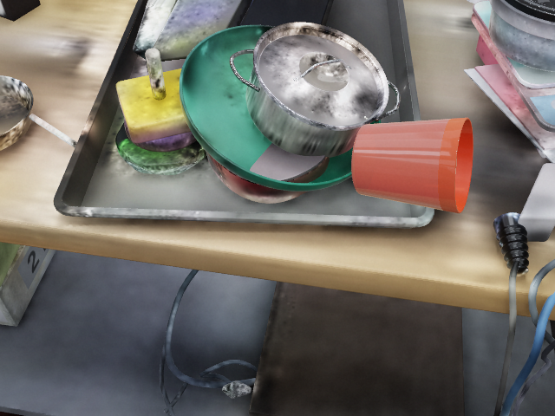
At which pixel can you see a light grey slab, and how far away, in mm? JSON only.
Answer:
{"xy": [536, 217], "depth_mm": 488}

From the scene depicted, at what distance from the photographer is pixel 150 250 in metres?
0.529

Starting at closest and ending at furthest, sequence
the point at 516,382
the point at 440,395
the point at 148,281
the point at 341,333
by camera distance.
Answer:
the point at 516,382 < the point at 440,395 < the point at 341,333 < the point at 148,281

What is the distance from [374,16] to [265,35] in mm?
266

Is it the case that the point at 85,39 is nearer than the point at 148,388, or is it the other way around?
the point at 85,39

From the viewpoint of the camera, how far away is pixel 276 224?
20.77 inches

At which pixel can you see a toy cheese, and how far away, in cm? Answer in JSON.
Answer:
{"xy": [157, 111], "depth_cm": 54.5}

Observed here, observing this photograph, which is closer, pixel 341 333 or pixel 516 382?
pixel 516 382

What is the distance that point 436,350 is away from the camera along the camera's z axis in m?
1.146

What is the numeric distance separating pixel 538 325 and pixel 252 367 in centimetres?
74.1

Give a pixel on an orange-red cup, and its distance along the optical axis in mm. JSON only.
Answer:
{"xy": [388, 166], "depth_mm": 476}

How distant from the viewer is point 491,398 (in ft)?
3.648

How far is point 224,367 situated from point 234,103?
2.370ft

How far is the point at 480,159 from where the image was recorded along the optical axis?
0.580 metres

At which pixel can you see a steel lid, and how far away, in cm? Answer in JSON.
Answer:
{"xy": [342, 68], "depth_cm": 53.6}

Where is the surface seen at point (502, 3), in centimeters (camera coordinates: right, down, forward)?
(20.1, -18.3, 54.9)

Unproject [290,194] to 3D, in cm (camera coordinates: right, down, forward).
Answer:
(1.2, -1.1, 53.1)

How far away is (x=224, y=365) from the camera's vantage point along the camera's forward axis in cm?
114.5

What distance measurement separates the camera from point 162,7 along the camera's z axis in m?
0.716

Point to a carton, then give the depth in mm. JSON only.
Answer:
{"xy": [18, 296], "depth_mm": 1222}

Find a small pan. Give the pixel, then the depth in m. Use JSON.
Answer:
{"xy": [8, 117], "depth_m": 0.625}

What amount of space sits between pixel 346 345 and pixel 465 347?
0.768ft

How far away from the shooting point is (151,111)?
0.545 metres
